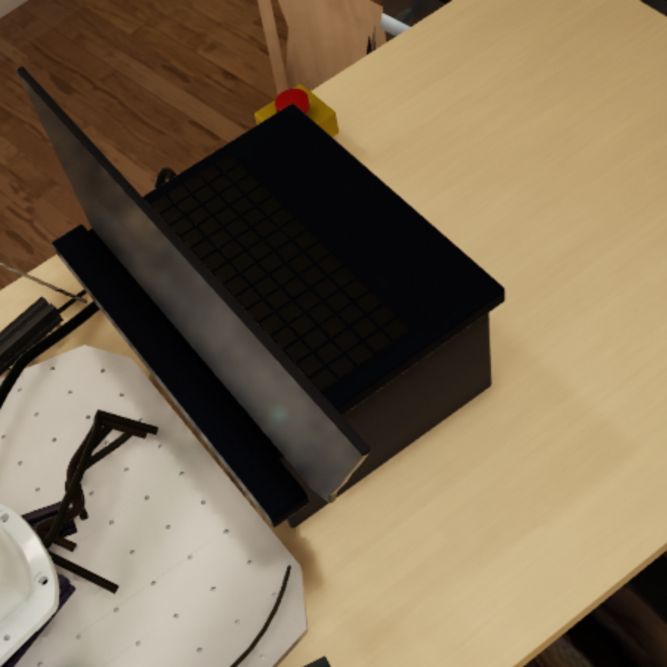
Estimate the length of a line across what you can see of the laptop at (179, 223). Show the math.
Real size: about 37.6 cm
Edges: (25, 88), (373, 393)
Size in the image = sqrt((373 - 25)^2 + (393 - 88)^2) = 463 px
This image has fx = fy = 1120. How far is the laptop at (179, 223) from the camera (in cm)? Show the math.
Depth = focal length * real size / size in the image = 1120 * 37.6 / 463 = 91.0 cm
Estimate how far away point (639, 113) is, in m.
1.242
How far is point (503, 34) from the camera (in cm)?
135.2
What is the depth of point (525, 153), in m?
1.237
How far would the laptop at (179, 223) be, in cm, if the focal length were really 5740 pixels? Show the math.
Depth = focal length * real size / size in the image = 5740 * 37.6 / 463 = 466.1 cm
